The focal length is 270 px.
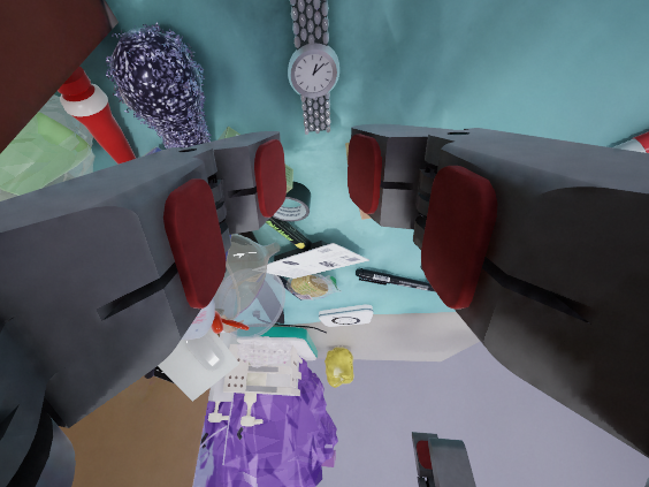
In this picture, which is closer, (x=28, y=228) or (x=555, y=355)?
(x=28, y=228)

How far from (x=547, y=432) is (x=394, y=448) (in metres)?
0.730

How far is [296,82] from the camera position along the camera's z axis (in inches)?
5.37

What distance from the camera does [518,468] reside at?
4.800 ft

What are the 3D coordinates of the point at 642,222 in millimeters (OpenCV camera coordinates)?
(37, -3, 39)

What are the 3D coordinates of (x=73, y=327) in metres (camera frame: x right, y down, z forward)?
(-0.042, 0.014, 0.039)

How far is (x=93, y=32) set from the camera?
0.096m

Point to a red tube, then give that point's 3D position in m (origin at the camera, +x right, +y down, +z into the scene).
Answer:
(73, 91), at (-0.134, -0.081, 0.117)

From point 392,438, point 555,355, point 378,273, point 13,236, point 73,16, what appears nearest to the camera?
point 13,236

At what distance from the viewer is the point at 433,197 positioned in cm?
7.0

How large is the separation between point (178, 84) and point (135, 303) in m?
0.112

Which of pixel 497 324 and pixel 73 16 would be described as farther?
pixel 73 16

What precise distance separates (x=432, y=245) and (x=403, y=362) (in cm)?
179.4

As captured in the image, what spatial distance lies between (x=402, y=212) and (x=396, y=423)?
1.748m

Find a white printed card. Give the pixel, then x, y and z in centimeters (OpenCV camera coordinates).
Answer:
[341,256], at (1.1, 1.0, 28.8)

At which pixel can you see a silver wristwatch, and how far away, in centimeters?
(308, 9), 11.1 centimeters

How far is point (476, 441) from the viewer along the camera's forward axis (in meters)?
1.510

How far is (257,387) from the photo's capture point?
1.988ft

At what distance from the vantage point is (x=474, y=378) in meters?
1.647

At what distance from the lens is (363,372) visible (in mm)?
1664

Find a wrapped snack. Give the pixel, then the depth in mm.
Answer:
(318, 288), 358 mm
